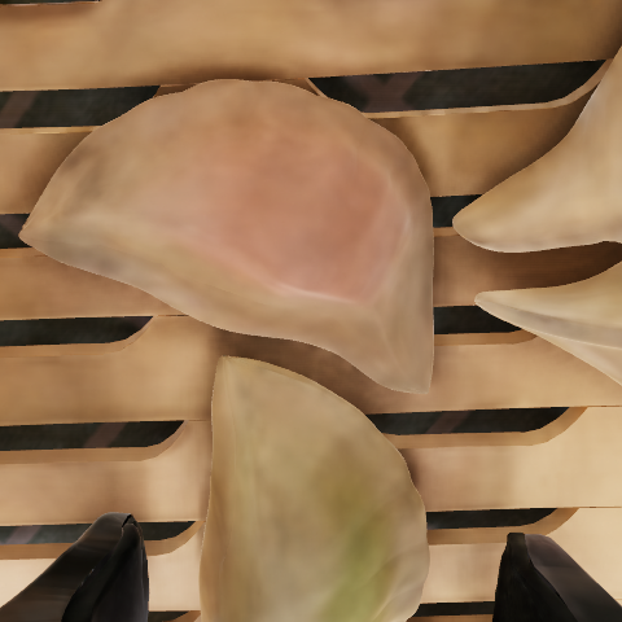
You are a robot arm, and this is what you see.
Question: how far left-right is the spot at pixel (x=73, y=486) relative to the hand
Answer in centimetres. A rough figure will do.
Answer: 3 cm to the left

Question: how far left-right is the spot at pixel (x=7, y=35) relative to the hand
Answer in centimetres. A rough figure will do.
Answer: 4 cm to the left

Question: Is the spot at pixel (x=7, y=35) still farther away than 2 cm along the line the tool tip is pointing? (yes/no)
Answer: No

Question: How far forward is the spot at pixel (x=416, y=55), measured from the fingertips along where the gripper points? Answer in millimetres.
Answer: 9 mm

